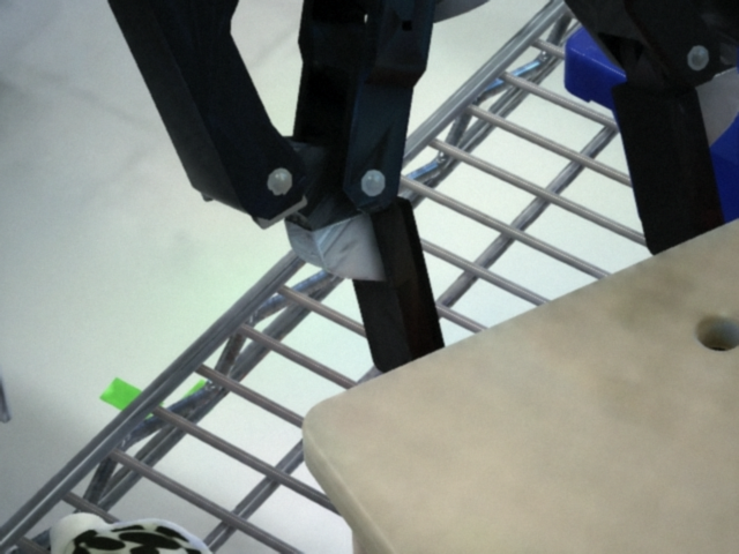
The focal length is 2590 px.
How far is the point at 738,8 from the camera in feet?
1.69

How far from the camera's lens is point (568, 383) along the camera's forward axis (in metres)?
0.46

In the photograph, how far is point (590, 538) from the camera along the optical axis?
1.437ft

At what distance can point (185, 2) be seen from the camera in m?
0.46

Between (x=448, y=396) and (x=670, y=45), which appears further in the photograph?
(x=670, y=45)

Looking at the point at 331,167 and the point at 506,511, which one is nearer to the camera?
the point at 506,511

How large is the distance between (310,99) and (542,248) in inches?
12.17

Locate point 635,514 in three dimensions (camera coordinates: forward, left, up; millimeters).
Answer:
(441, -45, -40)

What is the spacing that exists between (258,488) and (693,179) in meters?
0.26

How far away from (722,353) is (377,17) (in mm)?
88

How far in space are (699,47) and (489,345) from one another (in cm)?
8.2

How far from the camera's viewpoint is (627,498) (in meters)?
0.44

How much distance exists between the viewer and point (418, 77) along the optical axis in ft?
1.58

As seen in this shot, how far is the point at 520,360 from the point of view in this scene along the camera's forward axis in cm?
46.7

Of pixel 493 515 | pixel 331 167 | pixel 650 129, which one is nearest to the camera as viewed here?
pixel 493 515

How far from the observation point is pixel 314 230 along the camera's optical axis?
1.602ft

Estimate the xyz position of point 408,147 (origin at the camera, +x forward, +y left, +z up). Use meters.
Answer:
(0.828, -0.012, 0.042)

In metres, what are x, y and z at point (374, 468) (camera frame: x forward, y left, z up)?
(0.450, -0.001, -0.033)

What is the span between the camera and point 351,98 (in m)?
0.48

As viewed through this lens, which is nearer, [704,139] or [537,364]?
[537,364]

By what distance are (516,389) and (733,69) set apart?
0.10 meters

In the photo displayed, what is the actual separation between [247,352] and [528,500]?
1.185 ft

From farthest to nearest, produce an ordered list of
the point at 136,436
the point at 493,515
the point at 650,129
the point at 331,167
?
1. the point at 136,436
2. the point at 650,129
3. the point at 331,167
4. the point at 493,515
